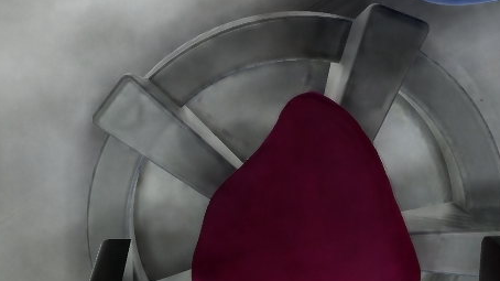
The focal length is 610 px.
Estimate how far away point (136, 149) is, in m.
0.17
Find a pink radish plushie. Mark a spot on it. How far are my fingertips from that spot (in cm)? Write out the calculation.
Where the fingertips would meet: pixel (297, 249), depth ≈ 16.3 cm
Pink radish plushie: pixel (259, 230), depth ≈ 13.9 cm
Forward = object depth − fingertip depth = 13.9 − 16.3 = -2.4 cm
Right of the fingertips ≈ -1.3 cm
Down from the fingertips ≈ -1.1 cm
Total distance = √(forward² + right² + down²) = √((-2.4)² + (-1.3)² + (-1.1)²) = 2.9 cm
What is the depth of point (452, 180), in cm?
19.3
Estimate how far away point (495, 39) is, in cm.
19.1
